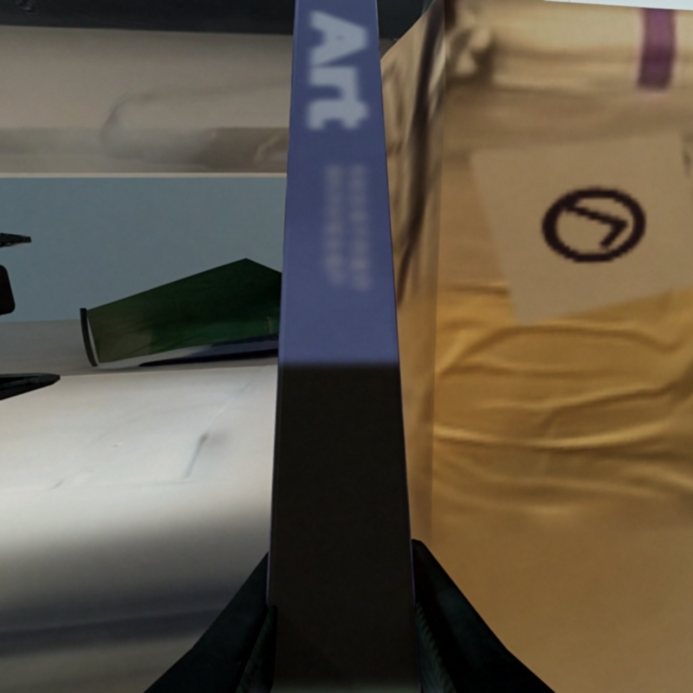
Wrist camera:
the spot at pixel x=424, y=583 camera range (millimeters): 74
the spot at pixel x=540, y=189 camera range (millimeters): 141
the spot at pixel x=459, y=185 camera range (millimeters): 136
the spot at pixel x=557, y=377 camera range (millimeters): 151
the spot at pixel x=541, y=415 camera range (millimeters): 152
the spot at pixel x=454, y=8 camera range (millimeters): 126
